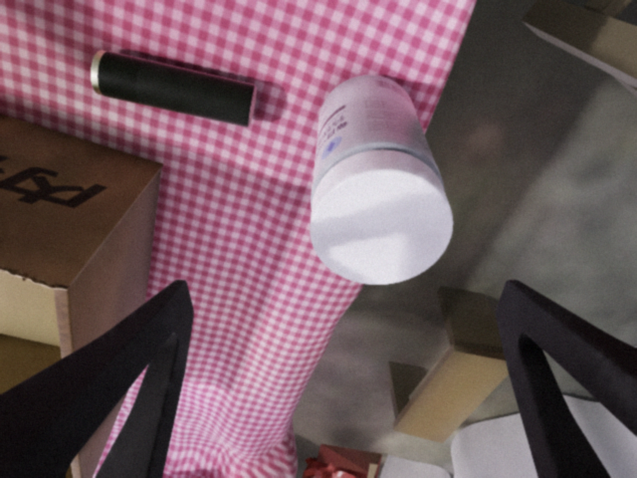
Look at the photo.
Query: What distance is there between the black tube @ [118, 82] and pixel [622, 185] (m)?
Result: They're about 0.799m apart.
Query: What distance is there between pixel [173, 330] and pixel [417, 52] (m)?
Result: They're about 0.172m apart.
Query: What distance is there between pixel [378, 157] and pixel [32, 356] (m)?
Result: They're about 0.335m apart.
Query: What distance is there between pixel [106, 313] and pixel [356, 384] (m)?
Result: They're about 0.953m apart.
Query: Depth-wise, the black tube @ [118, 82] or pixel [356, 384]: which comes first?
Result: The closer one is the black tube @ [118, 82].
